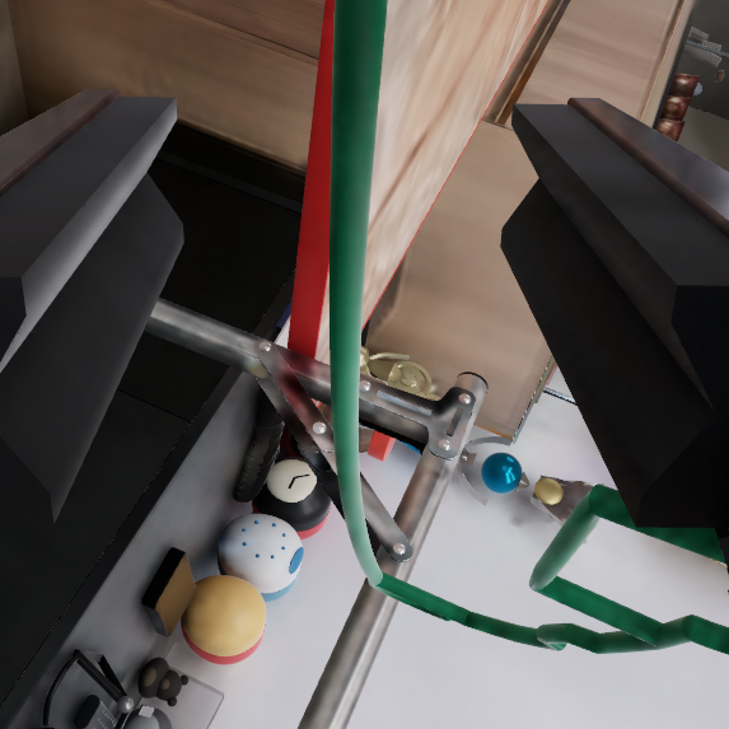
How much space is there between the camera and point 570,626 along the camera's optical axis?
0.913ft

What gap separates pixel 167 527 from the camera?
42.32 inches

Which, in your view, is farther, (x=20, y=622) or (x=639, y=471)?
(x=20, y=622)

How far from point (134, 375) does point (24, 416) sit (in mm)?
1047

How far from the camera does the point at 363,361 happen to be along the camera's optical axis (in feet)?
4.799

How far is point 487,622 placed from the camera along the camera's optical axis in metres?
0.340

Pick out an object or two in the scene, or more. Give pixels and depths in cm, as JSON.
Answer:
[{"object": "wooden cabinet", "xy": [613, 12], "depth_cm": 137.2}, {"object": "black stand", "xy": [110, 682], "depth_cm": 93.6}]

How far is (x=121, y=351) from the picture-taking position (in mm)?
94

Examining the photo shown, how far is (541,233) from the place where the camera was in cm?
11.8

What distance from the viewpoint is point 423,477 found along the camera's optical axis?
567 mm

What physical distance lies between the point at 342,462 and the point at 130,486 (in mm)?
838

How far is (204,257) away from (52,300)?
115.6 cm

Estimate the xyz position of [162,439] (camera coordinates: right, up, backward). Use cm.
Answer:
(-22.2, -8.2, -104.4)

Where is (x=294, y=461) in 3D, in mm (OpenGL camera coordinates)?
(-103, -141, -1394)

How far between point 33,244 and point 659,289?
4.6cm

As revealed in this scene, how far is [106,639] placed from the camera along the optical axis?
40.35 inches

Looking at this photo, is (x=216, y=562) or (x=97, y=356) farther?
(x=216, y=562)

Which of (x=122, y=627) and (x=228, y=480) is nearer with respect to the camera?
(x=122, y=627)
